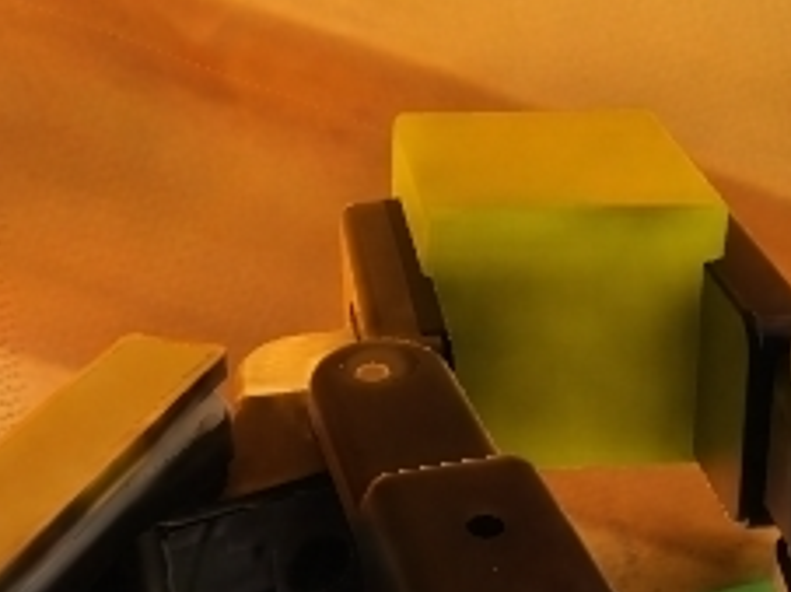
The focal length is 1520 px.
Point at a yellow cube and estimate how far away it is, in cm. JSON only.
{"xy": [544, 264], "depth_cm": 14.5}
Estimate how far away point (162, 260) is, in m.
0.214
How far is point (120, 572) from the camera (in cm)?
11.7
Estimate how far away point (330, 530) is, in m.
0.121
